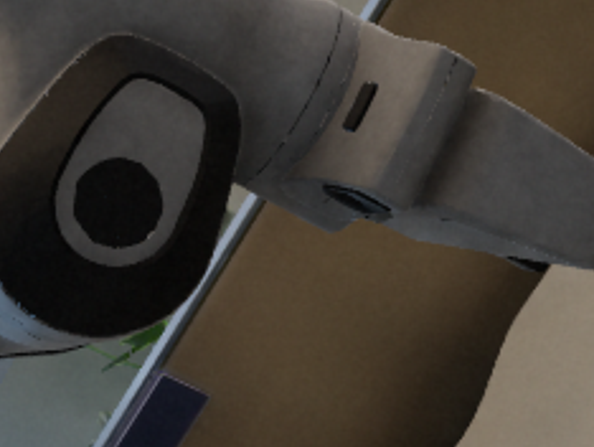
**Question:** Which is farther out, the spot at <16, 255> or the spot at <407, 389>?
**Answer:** the spot at <407, 389>

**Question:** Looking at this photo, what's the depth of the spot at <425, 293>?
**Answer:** 1.2 m

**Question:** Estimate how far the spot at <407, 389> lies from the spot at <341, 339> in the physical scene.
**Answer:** 0.1 m

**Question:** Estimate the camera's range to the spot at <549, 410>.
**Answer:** 1.1 m

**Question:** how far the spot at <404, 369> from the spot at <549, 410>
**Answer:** 0.2 m

